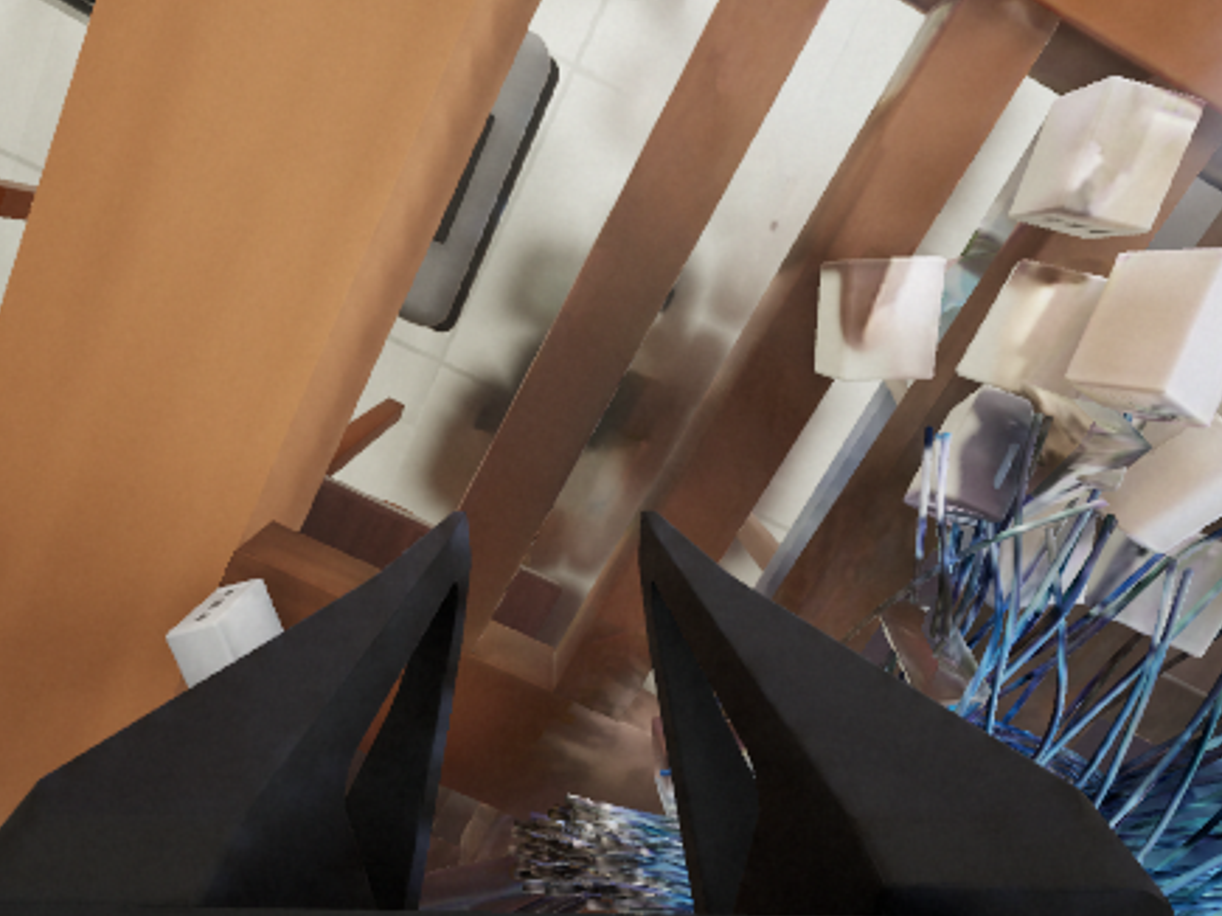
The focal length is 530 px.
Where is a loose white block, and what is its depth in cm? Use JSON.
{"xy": [855, 316], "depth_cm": 13.9}
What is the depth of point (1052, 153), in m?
0.140
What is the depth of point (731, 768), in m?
0.082
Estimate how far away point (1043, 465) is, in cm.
13.1
